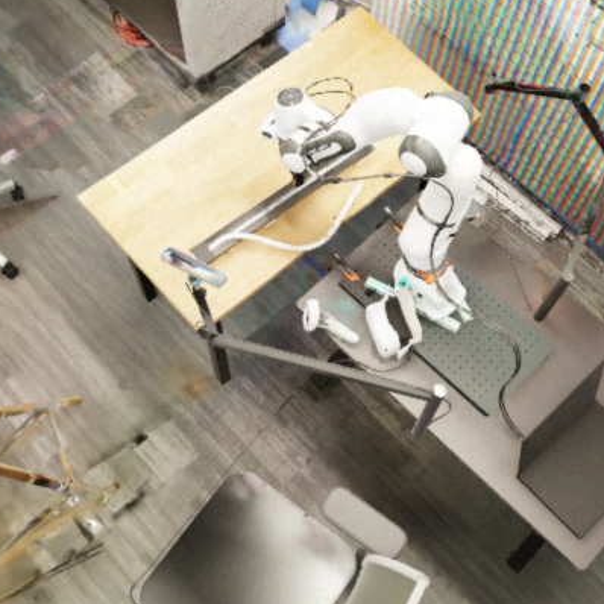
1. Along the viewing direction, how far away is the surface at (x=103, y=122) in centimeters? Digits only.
363
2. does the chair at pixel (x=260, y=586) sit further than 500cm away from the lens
No.
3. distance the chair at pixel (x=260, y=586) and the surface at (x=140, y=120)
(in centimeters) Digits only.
214
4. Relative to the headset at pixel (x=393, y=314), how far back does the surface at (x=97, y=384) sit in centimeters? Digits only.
78
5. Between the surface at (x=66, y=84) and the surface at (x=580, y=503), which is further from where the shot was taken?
surface at (x=66, y=84)
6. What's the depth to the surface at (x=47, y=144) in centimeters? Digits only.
357
